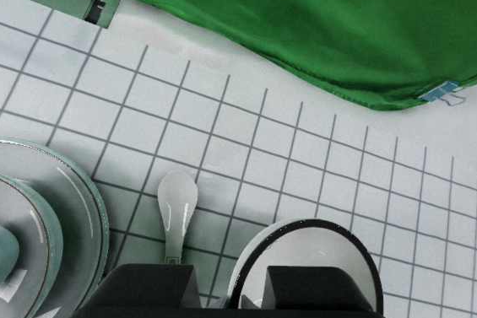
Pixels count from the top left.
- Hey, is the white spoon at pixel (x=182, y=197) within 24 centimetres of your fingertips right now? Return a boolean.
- True
